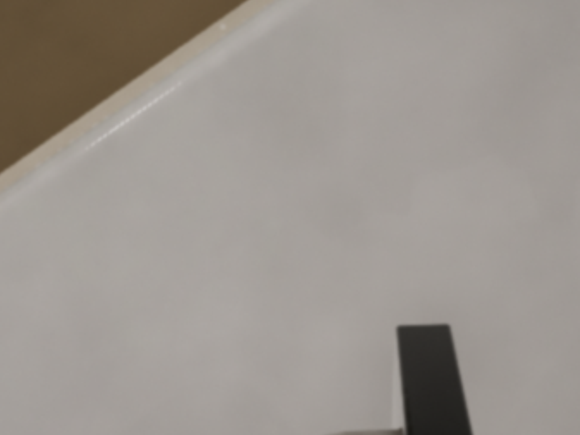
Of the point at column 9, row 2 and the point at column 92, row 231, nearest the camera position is the point at column 92, row 231.
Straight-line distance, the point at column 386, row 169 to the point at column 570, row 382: 0.051 m.
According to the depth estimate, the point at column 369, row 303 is 0.221 m from the camera.
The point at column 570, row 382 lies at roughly 0.224 m from the camera.
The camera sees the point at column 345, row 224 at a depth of 0.217 m.
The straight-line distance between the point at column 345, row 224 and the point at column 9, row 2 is 0.230 m.
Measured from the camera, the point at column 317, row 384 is 0.226 m away.
